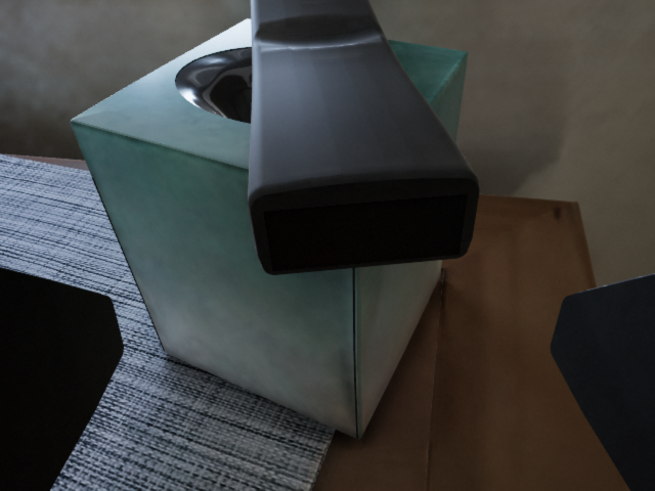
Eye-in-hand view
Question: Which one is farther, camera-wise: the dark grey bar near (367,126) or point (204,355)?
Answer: point (204,355)

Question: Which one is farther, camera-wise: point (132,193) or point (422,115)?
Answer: point (132,193)

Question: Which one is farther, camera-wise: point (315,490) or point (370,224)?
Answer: point (315,490)

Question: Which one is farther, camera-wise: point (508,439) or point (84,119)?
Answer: point (508,439)

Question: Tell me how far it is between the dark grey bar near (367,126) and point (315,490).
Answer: around 15.8 centimeters

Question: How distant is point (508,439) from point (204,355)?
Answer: around 13.9 centimeters

